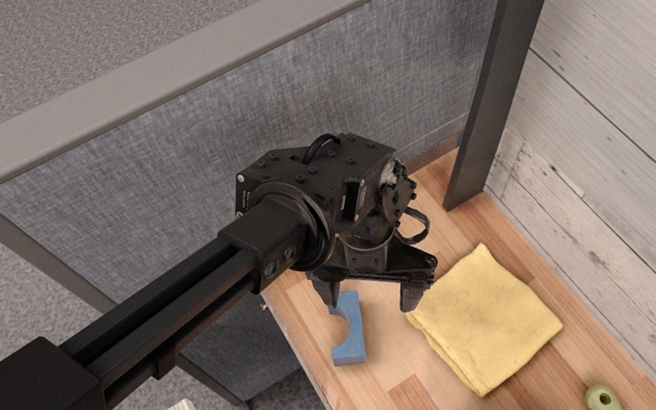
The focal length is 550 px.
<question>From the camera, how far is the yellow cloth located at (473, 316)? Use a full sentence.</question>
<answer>The photo places the yellow cloth located at (473, 316) at a depth of 510 millimetres.</answer>
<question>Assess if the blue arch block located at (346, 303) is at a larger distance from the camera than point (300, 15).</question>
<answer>yes</answer>
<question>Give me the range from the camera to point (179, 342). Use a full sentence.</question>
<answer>In this image, the depth of point (179, 342) is roughly 200 millimetres.</answer>
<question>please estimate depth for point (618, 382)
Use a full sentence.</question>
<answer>By my estimate, point (618, 382) is 483 millimetres from the camera.</answer>
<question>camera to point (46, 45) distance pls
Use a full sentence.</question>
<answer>Measured from the camera, point (46, 45) is 1608 millimetres away.</answer>
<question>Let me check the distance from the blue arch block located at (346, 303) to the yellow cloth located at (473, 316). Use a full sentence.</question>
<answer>A string stretched from the blue arch block located at (346, 303) to the yellow cloth located at (473, 316) would measure 118 millimetres.</answer>
